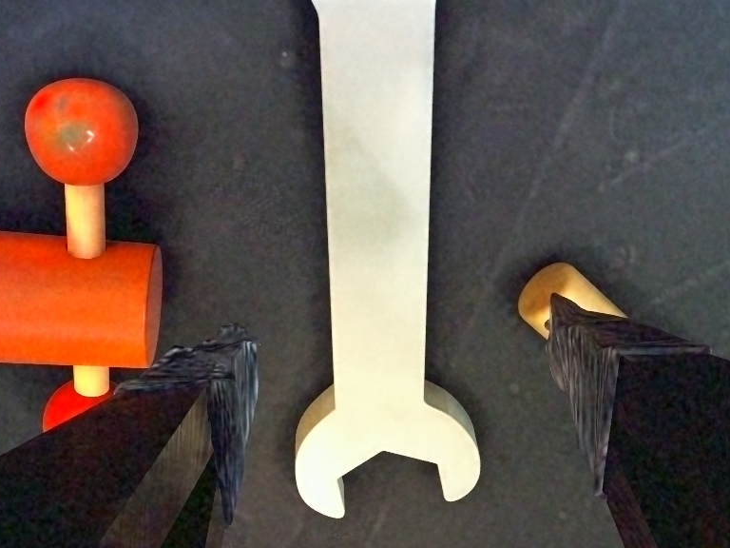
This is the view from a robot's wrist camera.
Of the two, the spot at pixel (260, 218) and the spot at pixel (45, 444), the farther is the spot at pixel (260, 218).
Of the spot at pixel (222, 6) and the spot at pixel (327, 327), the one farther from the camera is the spot at pixel (327, 327).
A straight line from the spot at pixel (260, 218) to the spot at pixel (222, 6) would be 0.05 metres long.
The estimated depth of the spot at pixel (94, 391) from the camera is 0.20 metres.
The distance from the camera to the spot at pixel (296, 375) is 0.22 metres.
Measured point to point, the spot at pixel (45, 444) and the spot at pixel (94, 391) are 0.10 metres apart.
